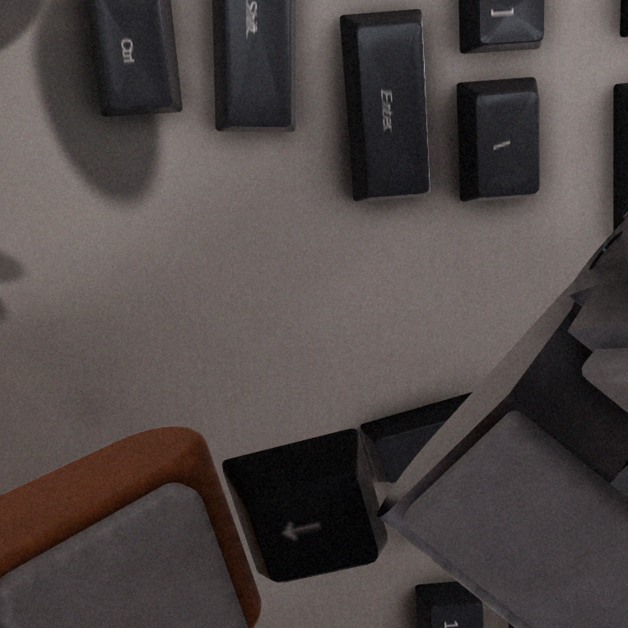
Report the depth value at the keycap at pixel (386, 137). Looks like 22.0 cm.
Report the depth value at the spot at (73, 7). Looks like 21.7 cm.
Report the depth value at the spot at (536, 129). Looks like 22.0 cm.
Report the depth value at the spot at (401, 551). Looks like 26.0 cm.
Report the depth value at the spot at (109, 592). Looks like 10.3 cm.
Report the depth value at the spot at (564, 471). Looks like 9.5 cm.
